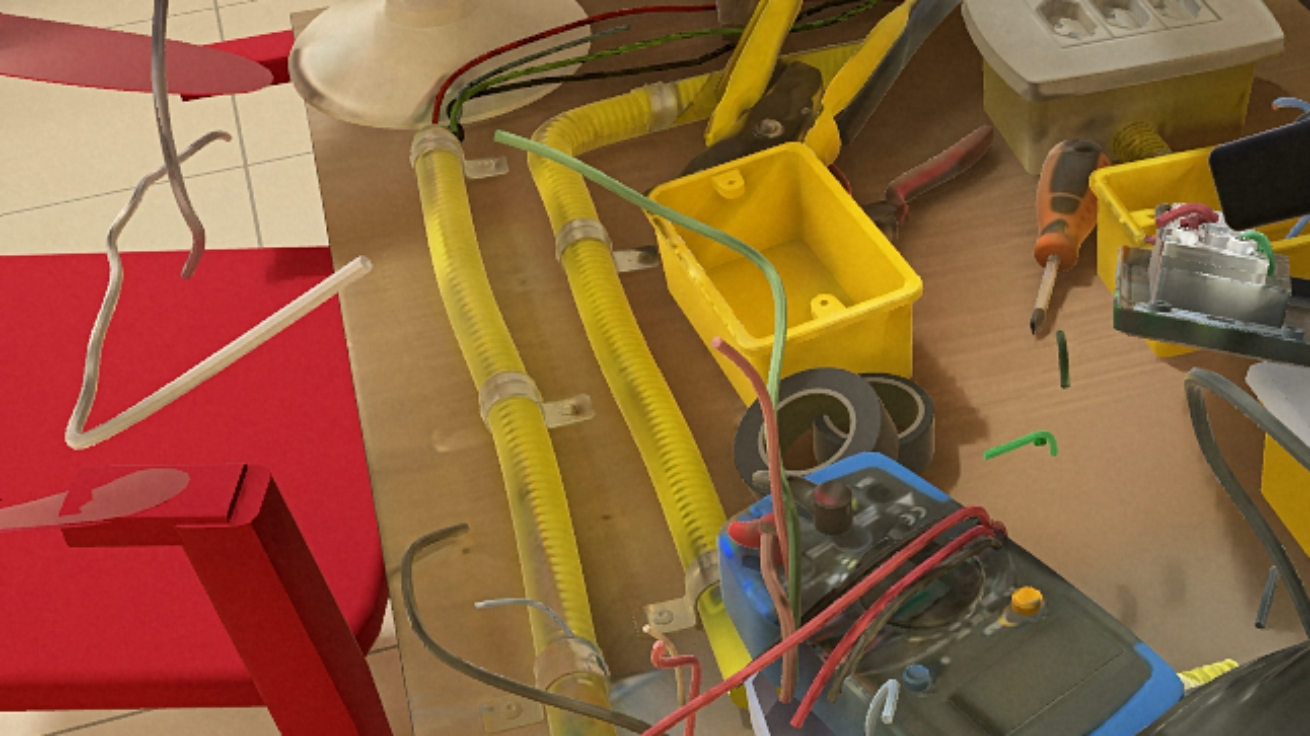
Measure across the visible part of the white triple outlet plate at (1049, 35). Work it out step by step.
Real span ≈ 12.2 cm
Edges: (979, 48), (1265, 4)
Span in pixels = √((1265 − 979)² + (48 − 4)²) = 289 px
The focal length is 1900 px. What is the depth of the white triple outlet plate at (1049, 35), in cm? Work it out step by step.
Distance from the camera = focal length × real span / span in pixels = 1900 × 12.2 / 289 = 80.2 cm
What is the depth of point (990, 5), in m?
0.80
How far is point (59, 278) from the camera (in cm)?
145.5
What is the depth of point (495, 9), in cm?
89.3
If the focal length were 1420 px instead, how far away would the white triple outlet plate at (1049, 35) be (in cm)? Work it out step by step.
Distance from the camera = focal length × real span / span in pixels = 1420 × 12.2 / 289 = 59.9 cm
